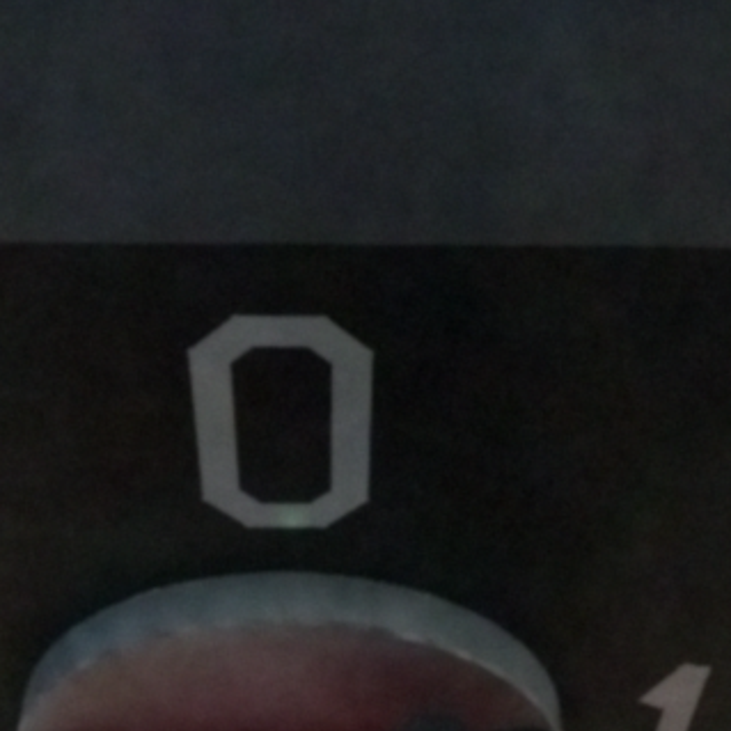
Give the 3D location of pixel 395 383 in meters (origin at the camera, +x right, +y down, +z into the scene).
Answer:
(0.002, 0.001, 0.090)

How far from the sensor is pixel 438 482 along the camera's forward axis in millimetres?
97

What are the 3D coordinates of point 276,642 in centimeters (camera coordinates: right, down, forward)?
(-0.7, 2.0, 10.2)

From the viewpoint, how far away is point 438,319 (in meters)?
0.086

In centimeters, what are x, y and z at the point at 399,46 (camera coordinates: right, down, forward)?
(0.2, -1.6, 7.3)

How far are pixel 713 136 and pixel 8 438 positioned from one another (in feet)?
0.161

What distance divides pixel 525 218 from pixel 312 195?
12 mm

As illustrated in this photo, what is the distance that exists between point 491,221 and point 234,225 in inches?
0.58

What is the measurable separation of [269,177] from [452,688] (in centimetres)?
4.7

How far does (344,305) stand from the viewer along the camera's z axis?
0.085 m

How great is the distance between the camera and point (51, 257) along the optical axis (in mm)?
82

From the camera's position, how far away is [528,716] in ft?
0.359

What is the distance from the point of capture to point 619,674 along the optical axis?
0.375 ft

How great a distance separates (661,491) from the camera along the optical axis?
0.321 ft

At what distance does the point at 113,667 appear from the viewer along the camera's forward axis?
0.341 feet

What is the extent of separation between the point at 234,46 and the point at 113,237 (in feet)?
0.048

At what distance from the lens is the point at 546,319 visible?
86 millimetres

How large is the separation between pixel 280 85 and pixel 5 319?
0.079 feet
